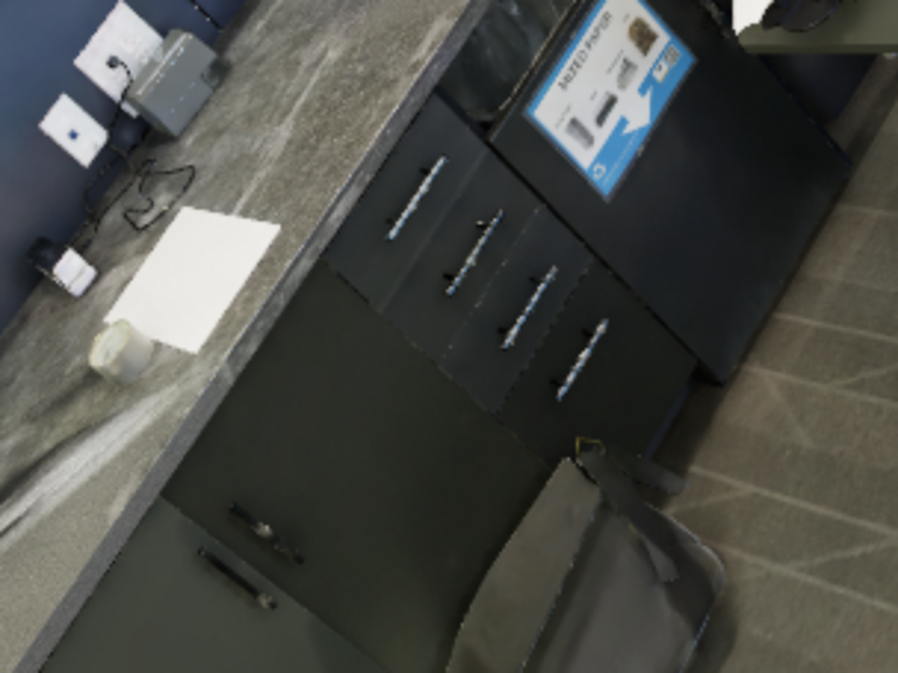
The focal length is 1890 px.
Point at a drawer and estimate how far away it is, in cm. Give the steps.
Pixel: (379, 225)
Edge pixels: (350, 285), (460, 120)
Size in pixels = √((460 - 350)² + (285 - 120)²) = 198 px
Actual size ≈ 30.2 cm
Distance from the camera = focal length · actual size / size in pixels = 1890 · 30.2 / 198 = 288.3 cm
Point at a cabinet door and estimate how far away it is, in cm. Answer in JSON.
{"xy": [657, 84], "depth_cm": 303.0}
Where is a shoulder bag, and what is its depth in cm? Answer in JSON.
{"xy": [553, 624], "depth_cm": 282.4}
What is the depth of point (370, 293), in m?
2.76
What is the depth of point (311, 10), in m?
3.13
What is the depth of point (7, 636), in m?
2.52
